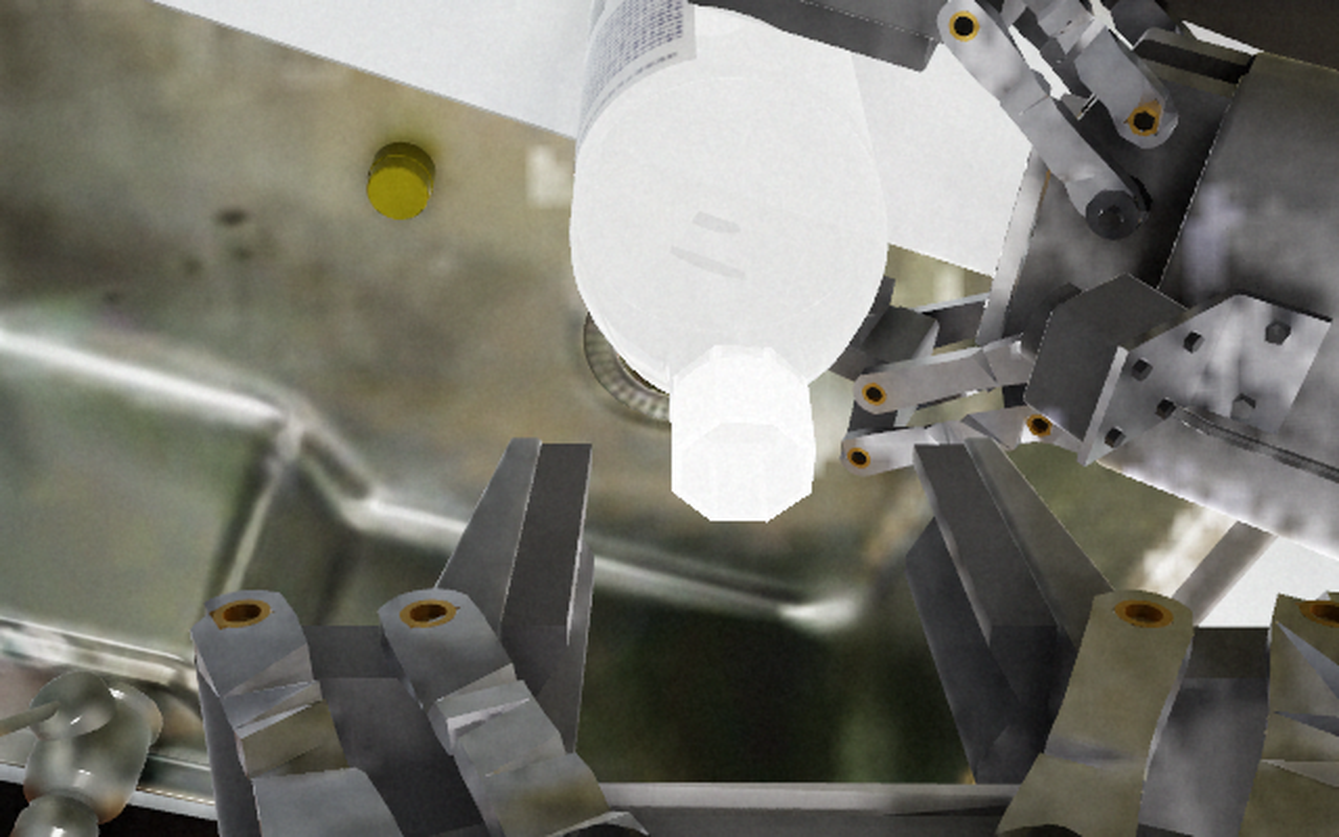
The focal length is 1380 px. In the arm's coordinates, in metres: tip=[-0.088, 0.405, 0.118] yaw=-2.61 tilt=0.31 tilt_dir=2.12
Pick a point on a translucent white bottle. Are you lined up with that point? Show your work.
Translucent white bottle: pixel (733, 279)
Where the gripper would land: (740, 376)
Gap right in the picture ≈ -0.001 m
Gap up in the picture ≈ 0.008 m
Picture right, in the arm's axes = (cos(yaw), sin(yaw)) = (cos(-2.61), sin(-2.61)) = (-0.862, -0.507)
Picture up, in the arm's axes = (-sin(yaw), cos(yaw)) = (0.507, -0.862)
Move = gap right × picture right + gap up × picture up = -0.001 × (-0.862, -0.507) + 0.008 × (0.507, -0.862) = (0.005, -0.006) m
Target = tip + move = (-0.088, 0.405) + (0.005, -0.006) = (-0.083, 0.399) m
Distance to move = √(0.005² + (-0.006)²) = 0.008 m
Lined up (within 0.02 m)? 0.008 < 0.02, so yes
